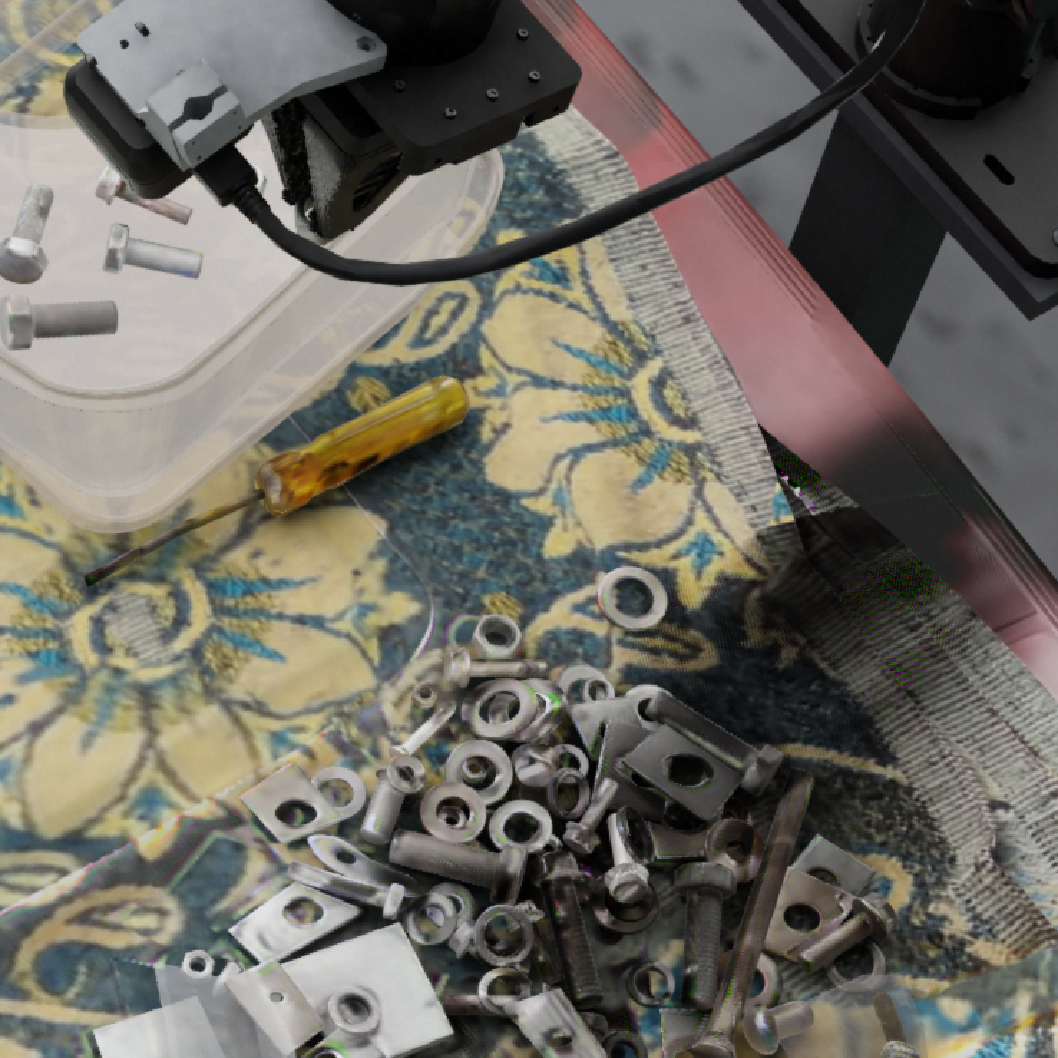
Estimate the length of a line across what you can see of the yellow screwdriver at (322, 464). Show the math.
True size: about 14.8 cm
Opposite edges: (84, 583), (467, 392)
Size in the image = sqrt((467 - 84)^2 + (583 - 392)^2) = 428 px
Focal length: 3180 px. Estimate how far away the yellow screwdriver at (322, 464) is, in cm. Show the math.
Distance from the camera = focal length * true size / size in the image = 3180 * 14.8 / 428 = 110.0 cm
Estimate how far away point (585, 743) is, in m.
1.043
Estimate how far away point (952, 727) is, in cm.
107.6
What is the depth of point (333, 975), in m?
0.989
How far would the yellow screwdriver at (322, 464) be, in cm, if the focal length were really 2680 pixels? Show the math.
Distance from the camera = focal length * true size / size in the image = 2680 * 14.8 / 428 = 92.7 cm
